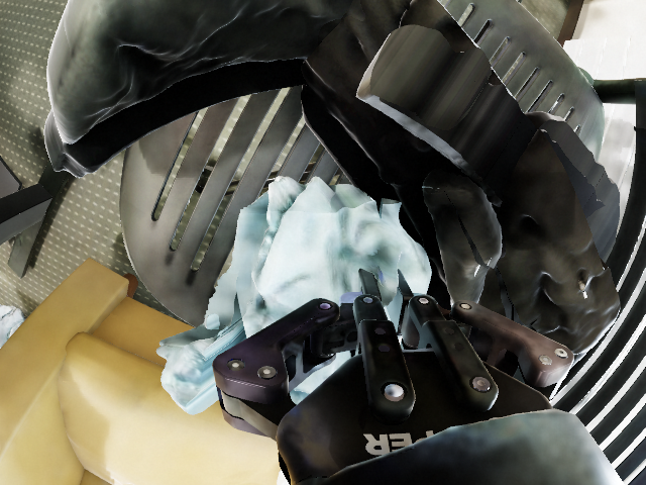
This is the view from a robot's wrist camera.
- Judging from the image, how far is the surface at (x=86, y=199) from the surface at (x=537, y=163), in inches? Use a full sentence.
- As the crow flies, the surface at (x=86, y=199) to the surface at (x=537, y=163) is 34.6 inches.
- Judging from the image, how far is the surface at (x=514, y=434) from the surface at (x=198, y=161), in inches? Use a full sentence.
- As the crow flies, the surface at (x=514, y=434) to the surface at (x=198, y=161) is 9.8 inches.
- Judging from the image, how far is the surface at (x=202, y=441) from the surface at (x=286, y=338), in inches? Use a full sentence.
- As the crow flies, the surface at (x=202, y=441) to the surface at (x=286, y=338) is 18.6 inches.
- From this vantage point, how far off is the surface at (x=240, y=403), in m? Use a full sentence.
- The surface at (x=240, y=403) is at a depth of 0.080 meters.
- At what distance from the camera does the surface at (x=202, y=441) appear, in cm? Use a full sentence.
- Relative to the camera, the surface at (x=202, y=441) sits at a depth of 41.0 centimeters.
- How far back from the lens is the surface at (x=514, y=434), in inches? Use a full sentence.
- The distance from the camera to the surface at (x=514, y=434) is 1.3 inches.
